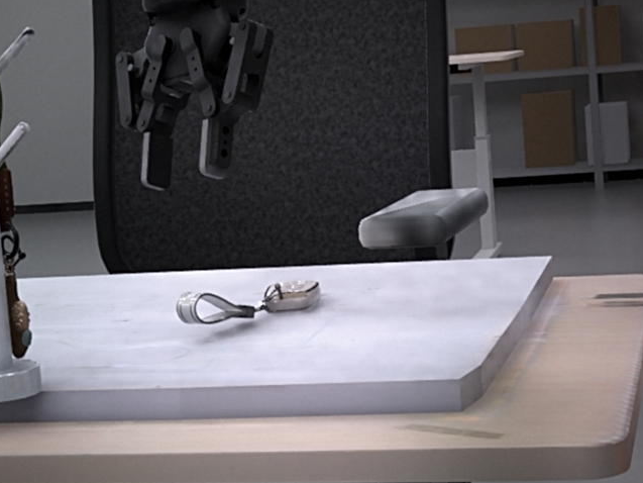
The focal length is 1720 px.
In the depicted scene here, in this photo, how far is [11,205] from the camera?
1.065 m

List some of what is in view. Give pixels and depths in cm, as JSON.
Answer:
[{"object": "white car key fob", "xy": [289, 301], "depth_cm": 129.6}]

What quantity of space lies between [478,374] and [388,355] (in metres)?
0.077

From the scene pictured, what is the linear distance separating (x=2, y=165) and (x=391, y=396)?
11.05 inches

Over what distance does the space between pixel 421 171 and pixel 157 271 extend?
37.6 cm

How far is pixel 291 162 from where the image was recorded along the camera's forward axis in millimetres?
2185

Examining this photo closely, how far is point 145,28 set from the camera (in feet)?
7.323

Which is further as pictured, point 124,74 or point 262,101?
point 262,101

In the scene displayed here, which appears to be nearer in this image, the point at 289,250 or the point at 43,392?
the point at 43,392

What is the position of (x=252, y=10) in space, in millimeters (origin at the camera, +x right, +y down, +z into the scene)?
(-89, -298, 2219)

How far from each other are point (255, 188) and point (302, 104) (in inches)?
4.81

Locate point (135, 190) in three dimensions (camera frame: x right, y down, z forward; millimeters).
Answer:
(-239, -66, 2211)

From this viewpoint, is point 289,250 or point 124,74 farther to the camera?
point 289,250

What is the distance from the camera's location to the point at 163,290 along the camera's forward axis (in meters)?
1.466

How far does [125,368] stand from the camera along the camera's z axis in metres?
1.126

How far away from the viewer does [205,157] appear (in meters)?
1.164

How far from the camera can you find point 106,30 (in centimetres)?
221.5

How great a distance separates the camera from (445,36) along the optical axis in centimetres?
209.6
